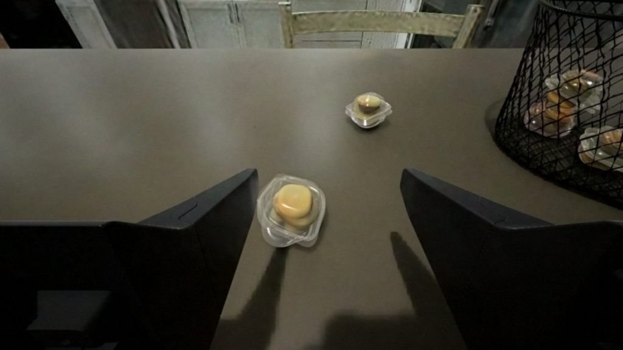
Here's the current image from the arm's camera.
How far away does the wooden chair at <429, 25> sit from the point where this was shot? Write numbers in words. five hundred ninety-seven millimetres
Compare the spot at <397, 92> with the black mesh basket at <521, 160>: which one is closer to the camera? the black mesh basket at <521, 160>
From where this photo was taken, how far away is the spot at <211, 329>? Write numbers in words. seventy-five millimetres
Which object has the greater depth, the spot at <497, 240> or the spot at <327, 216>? the spot at <327, 216>
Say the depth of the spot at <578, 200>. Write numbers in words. one hundred eighty-seven millimetres
